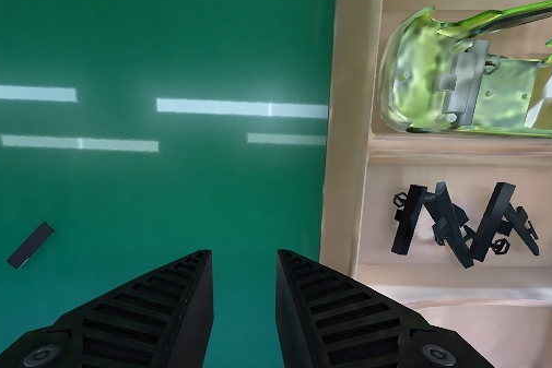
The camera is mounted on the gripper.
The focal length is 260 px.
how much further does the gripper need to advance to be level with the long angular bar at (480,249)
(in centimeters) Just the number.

5.6

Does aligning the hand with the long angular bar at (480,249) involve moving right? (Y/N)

Y.

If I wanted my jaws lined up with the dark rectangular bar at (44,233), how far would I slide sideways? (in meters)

left: 0.131

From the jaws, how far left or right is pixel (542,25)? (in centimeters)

right: 15.9

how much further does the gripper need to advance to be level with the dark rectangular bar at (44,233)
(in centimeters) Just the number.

7.8

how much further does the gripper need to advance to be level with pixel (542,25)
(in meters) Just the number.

0.073

